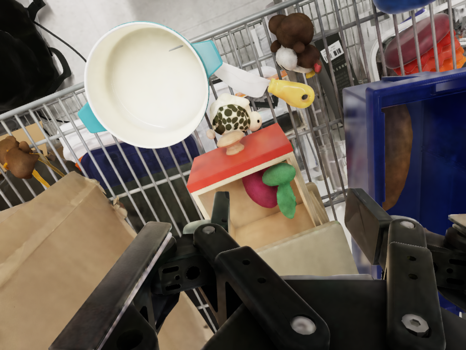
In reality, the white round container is 130 mm wide.
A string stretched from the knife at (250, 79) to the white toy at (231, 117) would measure 50 mm.
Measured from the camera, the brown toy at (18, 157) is 376 mm away.
